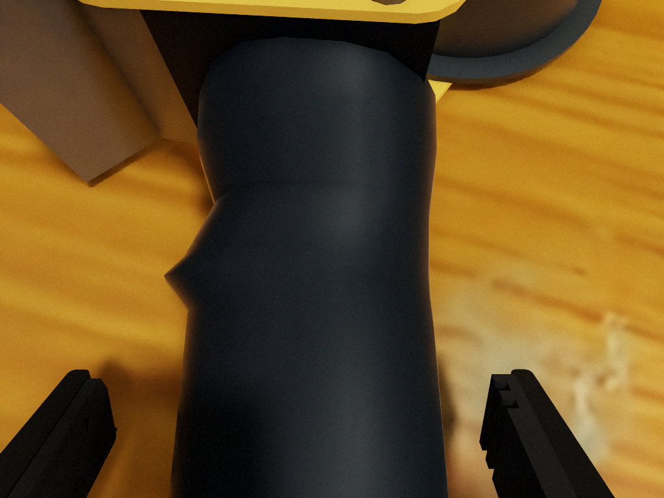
Q1. What depth does the camera see the spot at pixel <189, 484> at (centimetres)?
A1. It's 6.5 cm away.

Q2. What depth does the camera see the spot at pixel <366, 152> at (centimetres)?
A2. It's 7.2 cm away.

Q3. What depth does the camera see the spot at pixel <422, 240> at (centimetres)?
A3. It's 7.8 cm away.

Q4. What depth does the camera see the spot at pixel <21, 434> at (centimetres)?
A4. It's 7.1 cm away.

Q5. What depth does the camera see the spot at pixel <254, 3> at (centimetres)?
A5. It's 6.3 cm away.

Q6. What depth does the camera see the spot at pixel <261, 452> at (centimetres)?
A6. It's 6.3 cm away.

Q7. How much distance separates the camera from the spot at pixel <256, 310> (centimetres)?
A7. Looks like 6.9 cm.

